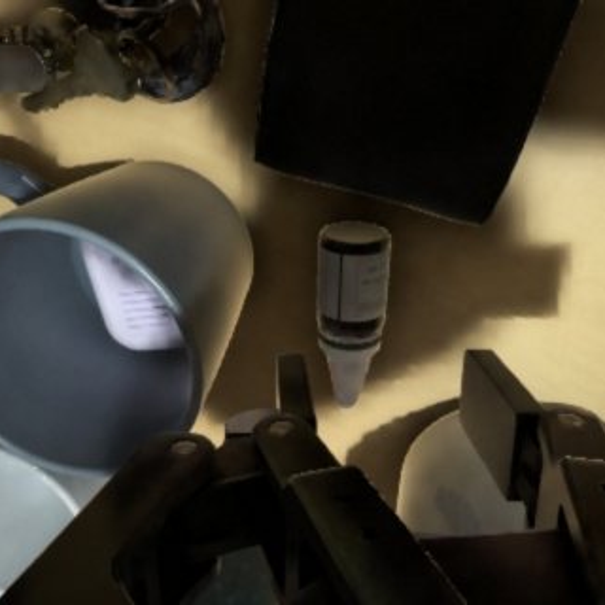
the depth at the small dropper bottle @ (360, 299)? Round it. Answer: Approx. 23 centimeters.
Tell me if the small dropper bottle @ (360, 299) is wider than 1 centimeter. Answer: Yes.
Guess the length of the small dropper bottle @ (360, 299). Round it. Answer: Approx. 4 centimeters.
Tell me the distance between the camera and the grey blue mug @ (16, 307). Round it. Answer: Approx. 23 centimeters.
